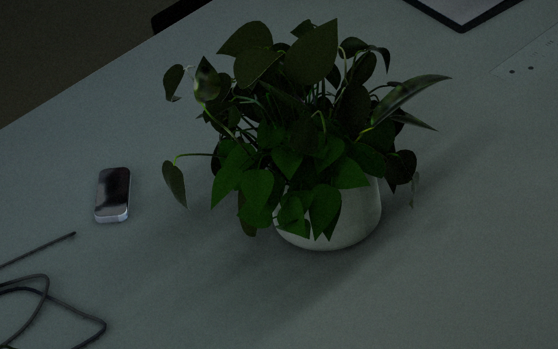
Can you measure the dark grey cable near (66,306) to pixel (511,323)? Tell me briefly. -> Just about 0.67 m.
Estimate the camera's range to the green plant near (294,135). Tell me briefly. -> It's roughly 2.20 m from the lens.
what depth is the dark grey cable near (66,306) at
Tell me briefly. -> The camera is 2.40 m from the dark grey cable near (66,306).
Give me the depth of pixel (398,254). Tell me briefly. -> 2.42 m from the camera.
